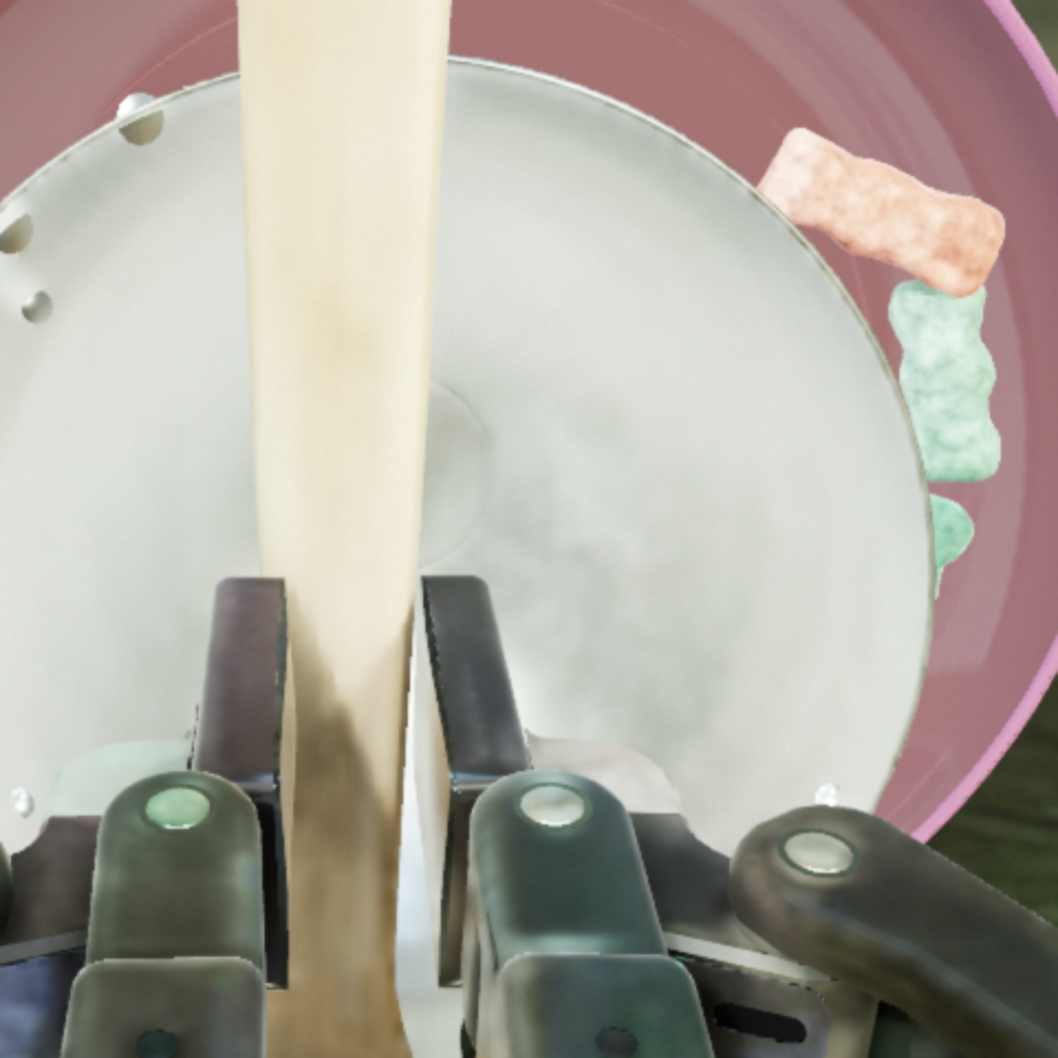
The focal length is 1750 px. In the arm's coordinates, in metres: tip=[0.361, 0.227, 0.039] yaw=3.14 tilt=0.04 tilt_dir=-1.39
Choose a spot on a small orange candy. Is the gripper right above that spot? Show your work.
Small orange candy: at (926, 223)
Spot straight below the gripper: (334, 392)
Error right in the image ≈ 0.077 m
Error up in the image ≈ 0.027 m
Image right, in the arm's axes = (cos(yaw), sin(yaw)) = (cos(3.14), sin(3.14)) = (-1.000, 0.002)
Image up, in the arm's axes = (-sin(yaw), cos(yaw)) = (-0.002, -1.000)
Move = error right · image right + error up · image up = 0.077 · (-1.000, 0.002) + 0.027 · (-0.002, -1.000) = (-0.077, -0.027) m
New position = tip + move = (0.361, 0.227) + (-0.077, -0.027) = (0.284, 0.200) m
Length of the move = √((-0.077)² + (-0.027)²) = 0.082 m
Lined up (within 0.02 m)? 0.082 ≥ 0.02, so no
